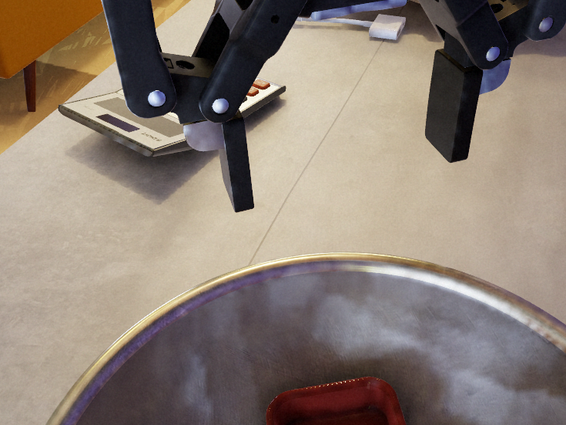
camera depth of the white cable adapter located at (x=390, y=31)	0.531 m
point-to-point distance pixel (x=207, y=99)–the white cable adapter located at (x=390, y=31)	0.405 m
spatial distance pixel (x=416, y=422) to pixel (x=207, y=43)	0.169 m
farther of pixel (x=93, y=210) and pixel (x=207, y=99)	pixel (x=93, y=210)
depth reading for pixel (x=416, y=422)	0.235 m
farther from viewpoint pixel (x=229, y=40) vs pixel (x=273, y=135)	pixel (x=273, y=135)
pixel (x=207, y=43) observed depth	0.181 m
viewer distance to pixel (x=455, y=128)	0.206 m
